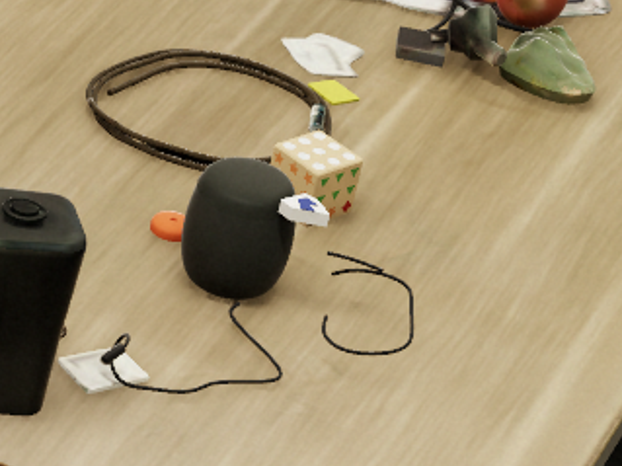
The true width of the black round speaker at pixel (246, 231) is 12 centimetres.
